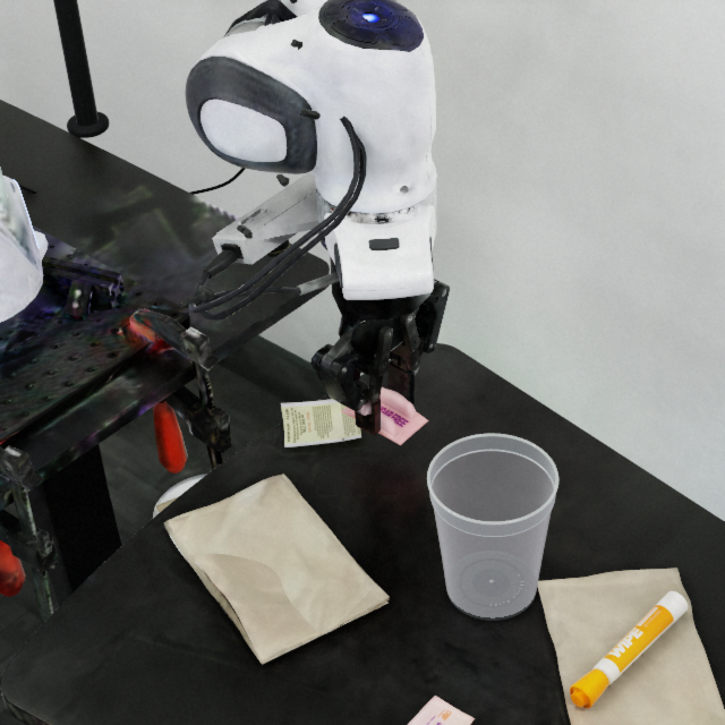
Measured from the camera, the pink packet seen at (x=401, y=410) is 49 inches away.
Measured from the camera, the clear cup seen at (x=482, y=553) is 42 inches away.
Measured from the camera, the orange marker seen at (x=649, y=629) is 43 inches away.
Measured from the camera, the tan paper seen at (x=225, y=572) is 46 inches away.
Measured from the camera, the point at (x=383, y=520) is 48 inches away.
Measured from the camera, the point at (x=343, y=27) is 40 inches away.
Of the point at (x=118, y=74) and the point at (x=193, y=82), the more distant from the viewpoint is the point at (x=118, y=74).
